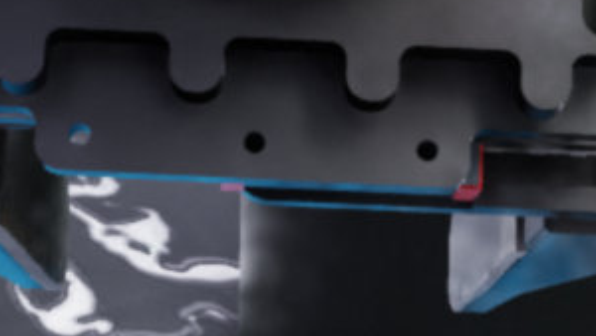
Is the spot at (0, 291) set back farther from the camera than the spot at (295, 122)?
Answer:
yes
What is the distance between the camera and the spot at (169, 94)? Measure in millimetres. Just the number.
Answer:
234
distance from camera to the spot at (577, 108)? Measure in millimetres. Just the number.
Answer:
235
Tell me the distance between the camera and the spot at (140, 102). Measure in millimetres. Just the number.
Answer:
234
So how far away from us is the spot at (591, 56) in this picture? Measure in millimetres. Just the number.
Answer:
231
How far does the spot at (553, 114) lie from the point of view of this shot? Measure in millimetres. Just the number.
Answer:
232
